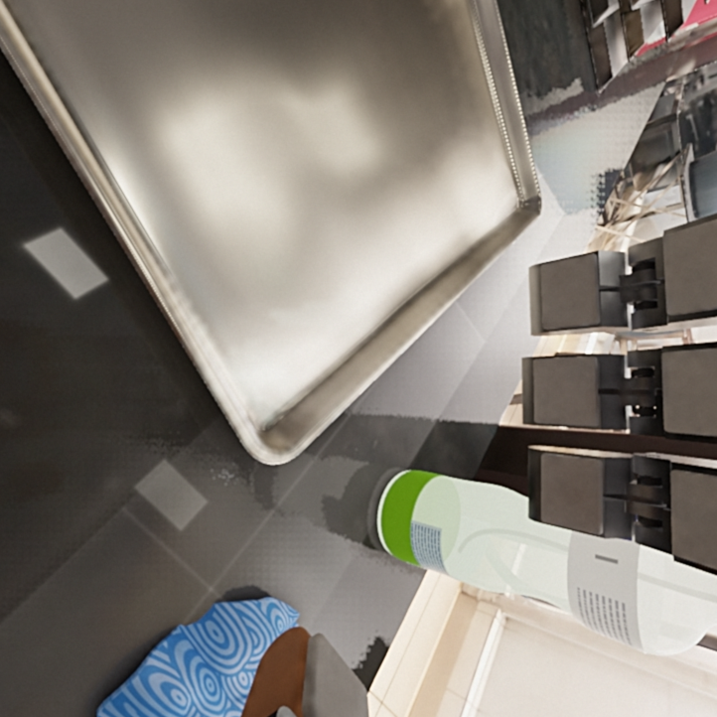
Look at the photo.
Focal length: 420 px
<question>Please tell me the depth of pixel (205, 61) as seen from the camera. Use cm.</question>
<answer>About 27.3 centimeters</answer>
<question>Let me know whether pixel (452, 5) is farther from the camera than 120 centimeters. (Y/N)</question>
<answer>N</answer>
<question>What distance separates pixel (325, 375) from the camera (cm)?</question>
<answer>About 33.4 centimeters</answer>
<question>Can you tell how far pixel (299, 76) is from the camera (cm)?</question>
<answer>About 33.0 centimeters</answer>
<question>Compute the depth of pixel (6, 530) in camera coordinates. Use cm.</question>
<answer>About 19.4 centimeters</answer>
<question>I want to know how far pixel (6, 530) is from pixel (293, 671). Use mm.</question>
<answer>About 178 millimeters</answer>
